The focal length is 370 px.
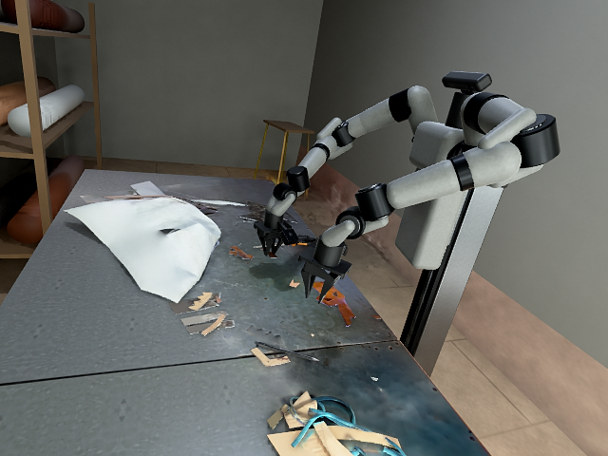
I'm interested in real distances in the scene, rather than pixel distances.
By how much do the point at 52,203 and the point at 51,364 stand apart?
76.94 inches

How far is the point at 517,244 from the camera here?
2139 mm

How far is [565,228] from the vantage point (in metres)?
1.884

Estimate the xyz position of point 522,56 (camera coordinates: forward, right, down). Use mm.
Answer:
(2120, 1246, -975)

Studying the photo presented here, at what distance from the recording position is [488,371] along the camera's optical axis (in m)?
2.169

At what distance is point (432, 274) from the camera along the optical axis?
1.228m

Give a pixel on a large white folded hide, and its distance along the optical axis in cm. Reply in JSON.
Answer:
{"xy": [141, 233], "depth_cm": 112.5}

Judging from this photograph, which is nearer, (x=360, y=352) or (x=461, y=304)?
(x=360, y=352)

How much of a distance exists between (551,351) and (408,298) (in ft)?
3.236

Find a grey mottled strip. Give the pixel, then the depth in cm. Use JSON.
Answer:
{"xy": [192, 322], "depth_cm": 87.8}

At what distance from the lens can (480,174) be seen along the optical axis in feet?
2.050

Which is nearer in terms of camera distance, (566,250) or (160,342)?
(160,342)

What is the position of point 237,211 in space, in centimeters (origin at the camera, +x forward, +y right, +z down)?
(156.5, -27.7, -7.0)

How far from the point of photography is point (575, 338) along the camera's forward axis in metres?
1.834

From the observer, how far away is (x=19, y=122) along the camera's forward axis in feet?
6.595

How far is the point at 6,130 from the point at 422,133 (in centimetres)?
228.6

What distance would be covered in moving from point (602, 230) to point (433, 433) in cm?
157.4

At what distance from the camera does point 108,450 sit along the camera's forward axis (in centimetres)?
57.9

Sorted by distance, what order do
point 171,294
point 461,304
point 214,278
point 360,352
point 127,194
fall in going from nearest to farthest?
point 360,352, point 171,294, point 214,278, point 127,194, point 461,304
